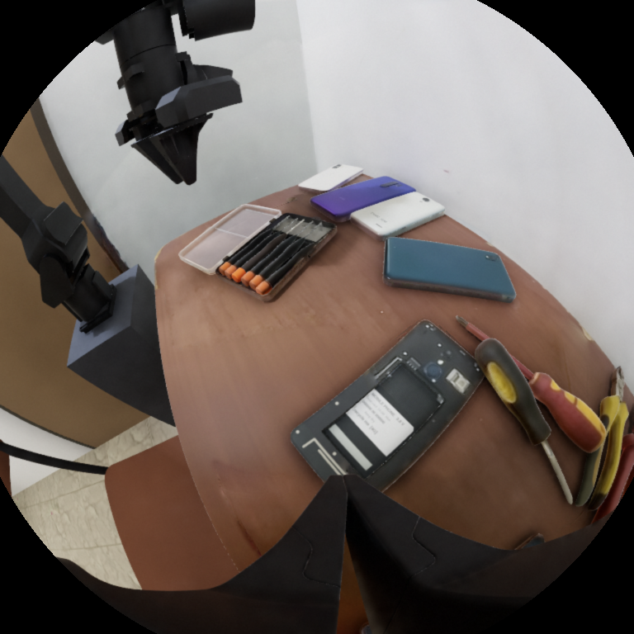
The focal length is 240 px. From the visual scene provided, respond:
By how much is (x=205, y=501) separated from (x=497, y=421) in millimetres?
219

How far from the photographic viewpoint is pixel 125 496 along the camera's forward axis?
0.995ft

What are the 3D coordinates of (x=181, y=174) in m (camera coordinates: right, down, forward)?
(-0.136, -0.142, 0.189)

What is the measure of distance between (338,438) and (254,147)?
0.58 meters

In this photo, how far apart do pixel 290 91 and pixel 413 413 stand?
633mm

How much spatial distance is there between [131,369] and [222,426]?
9.14 inches

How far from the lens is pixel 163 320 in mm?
229

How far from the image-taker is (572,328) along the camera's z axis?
16.5 centimetres

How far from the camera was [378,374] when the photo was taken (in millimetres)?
165

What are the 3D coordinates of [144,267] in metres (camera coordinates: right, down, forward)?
(-0.422, -0.120, 0.486)

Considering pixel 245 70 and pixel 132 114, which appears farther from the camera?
pixel 245 70

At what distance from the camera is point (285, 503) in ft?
0.41

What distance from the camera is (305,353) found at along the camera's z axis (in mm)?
191

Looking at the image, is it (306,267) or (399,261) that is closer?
(399,261)

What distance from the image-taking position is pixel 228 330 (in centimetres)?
21.2

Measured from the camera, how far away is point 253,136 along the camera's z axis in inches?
16.93

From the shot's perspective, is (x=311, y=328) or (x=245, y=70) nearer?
(x=311, y=328)
